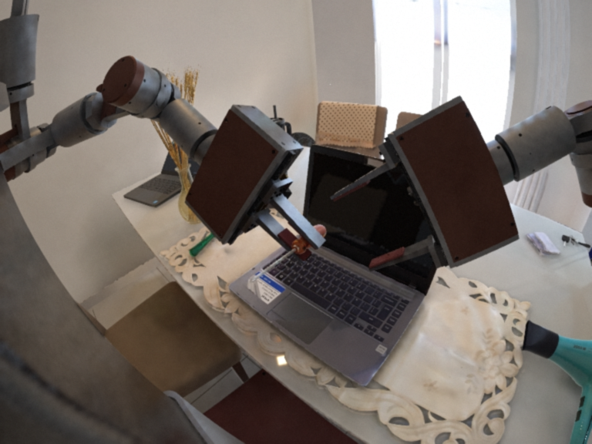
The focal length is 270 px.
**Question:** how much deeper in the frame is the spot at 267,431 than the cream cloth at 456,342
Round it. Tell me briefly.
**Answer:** Around 0.24 meters, I think.

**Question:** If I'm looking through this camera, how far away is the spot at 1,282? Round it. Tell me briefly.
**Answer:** Roughly 0.05 meters.

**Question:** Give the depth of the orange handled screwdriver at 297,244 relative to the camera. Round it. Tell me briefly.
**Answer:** Approximately 0.28 meters.

